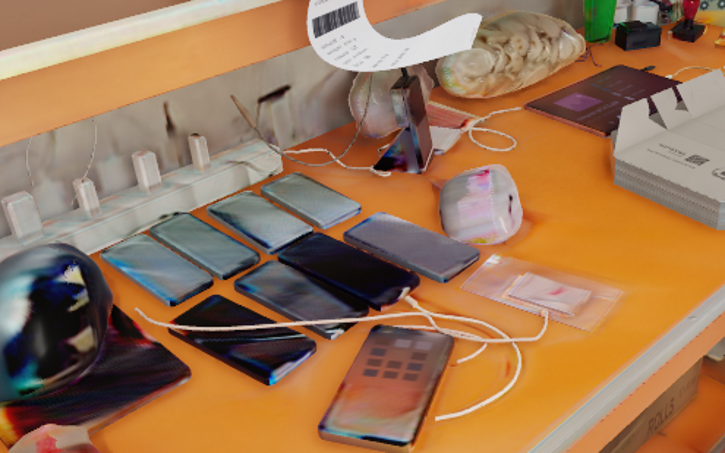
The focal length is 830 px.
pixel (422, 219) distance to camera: 107.2 centimeters.
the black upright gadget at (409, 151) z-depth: 116.8 centimeters.
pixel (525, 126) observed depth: 129.5 centimeters.
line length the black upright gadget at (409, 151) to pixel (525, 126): 23.4 centimeters.
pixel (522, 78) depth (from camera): 136.3 centimeters.
